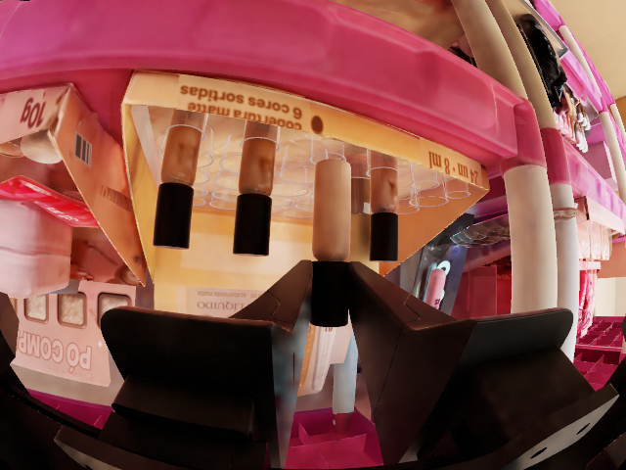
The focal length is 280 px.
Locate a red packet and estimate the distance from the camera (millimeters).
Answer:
[83,214], 140 millimeters

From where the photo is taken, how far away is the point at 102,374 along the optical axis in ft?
0.598

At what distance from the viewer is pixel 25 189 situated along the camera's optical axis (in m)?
0.089

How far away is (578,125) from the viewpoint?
42.9 centimetres

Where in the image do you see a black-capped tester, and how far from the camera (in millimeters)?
(327, 214), 103 millimeters

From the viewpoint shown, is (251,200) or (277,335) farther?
(251,200)

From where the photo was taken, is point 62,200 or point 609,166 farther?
point 609,166

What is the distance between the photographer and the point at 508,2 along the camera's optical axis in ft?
0.802

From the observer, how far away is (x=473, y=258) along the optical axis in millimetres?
345

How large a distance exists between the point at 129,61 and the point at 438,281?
1.035 feet

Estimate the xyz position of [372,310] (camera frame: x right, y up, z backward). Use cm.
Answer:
(1.7, -2.2, -7.8)

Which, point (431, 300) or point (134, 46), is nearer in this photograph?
point (134, 46)

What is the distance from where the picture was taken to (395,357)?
61mm

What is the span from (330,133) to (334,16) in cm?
5.3

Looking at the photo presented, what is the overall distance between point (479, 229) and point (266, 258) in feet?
0.643

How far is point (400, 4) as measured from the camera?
0.651ft

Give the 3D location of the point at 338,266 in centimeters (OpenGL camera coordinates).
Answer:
(0.9, -1.1, -10.0)

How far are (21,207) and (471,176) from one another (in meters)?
0.263

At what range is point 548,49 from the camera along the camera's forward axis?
236 millimetres
